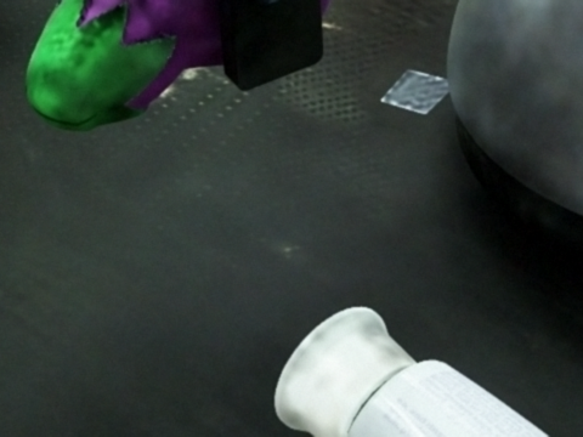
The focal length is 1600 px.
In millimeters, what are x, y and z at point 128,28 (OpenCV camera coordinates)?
(-34, -40, 335)

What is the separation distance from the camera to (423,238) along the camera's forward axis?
0.405 meters

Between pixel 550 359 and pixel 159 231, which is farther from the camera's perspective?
pixel 159 231

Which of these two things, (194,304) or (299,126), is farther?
(299,126)

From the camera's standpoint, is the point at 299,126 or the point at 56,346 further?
the point at 299,126

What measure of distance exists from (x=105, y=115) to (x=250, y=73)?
33 millimetres

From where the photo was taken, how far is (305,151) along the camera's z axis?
0.434 metres

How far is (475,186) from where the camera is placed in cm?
41.9

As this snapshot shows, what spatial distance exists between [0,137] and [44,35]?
11.4 cm

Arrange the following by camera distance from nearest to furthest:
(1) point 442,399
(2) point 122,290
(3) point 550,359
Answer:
(1) point 442,399, (3) point 550,359, (2) point 122,290

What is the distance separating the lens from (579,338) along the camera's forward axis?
1.230ft

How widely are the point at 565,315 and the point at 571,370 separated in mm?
18

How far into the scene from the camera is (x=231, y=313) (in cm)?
38.9

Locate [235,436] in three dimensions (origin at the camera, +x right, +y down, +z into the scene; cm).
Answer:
(-1.3, 4.9, 35.9)

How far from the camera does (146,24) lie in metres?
0.336

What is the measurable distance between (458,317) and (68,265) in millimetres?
100

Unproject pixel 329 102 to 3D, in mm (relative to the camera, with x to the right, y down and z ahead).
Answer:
(11, -33, 450)

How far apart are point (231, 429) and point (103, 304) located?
0.054m

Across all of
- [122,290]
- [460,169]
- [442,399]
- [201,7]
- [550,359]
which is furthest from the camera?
[460,169]

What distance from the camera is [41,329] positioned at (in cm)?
38.9

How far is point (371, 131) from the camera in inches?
17.28

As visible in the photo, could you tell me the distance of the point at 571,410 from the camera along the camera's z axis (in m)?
0.358

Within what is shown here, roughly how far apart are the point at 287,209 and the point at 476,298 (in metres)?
0.059
